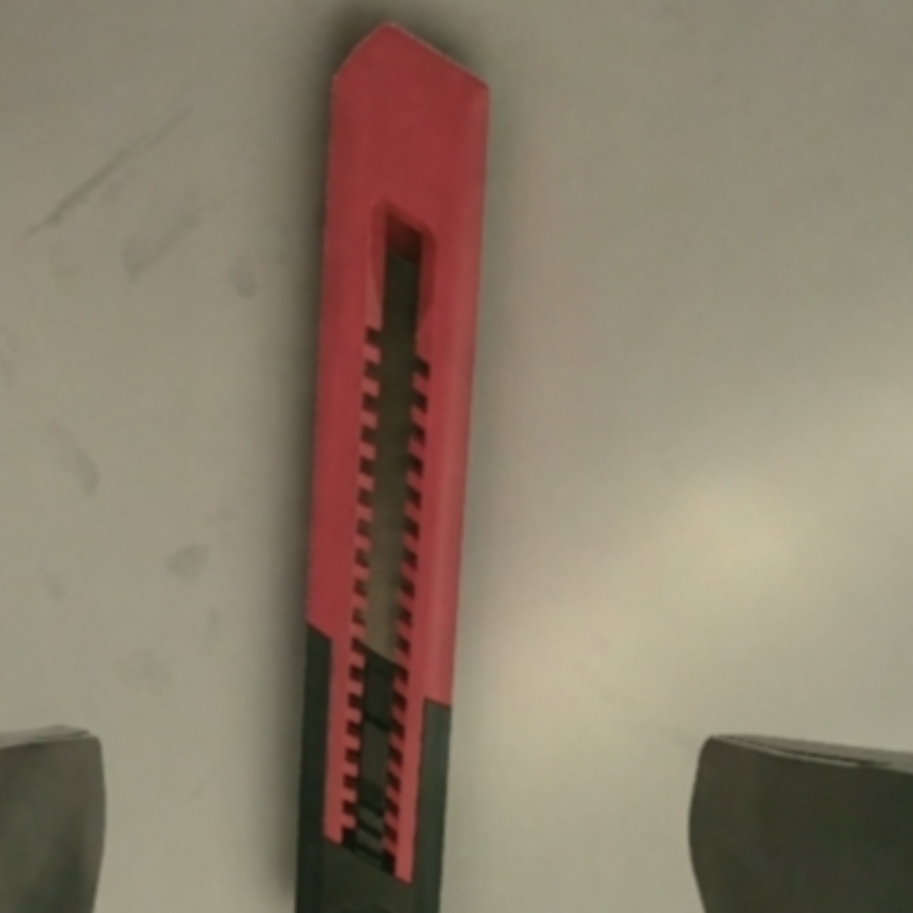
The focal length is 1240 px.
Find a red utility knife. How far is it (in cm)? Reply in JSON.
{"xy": [402, 103], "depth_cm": 16.8}
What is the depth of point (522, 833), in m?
0.219
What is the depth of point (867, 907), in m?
0.082
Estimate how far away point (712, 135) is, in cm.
18.0
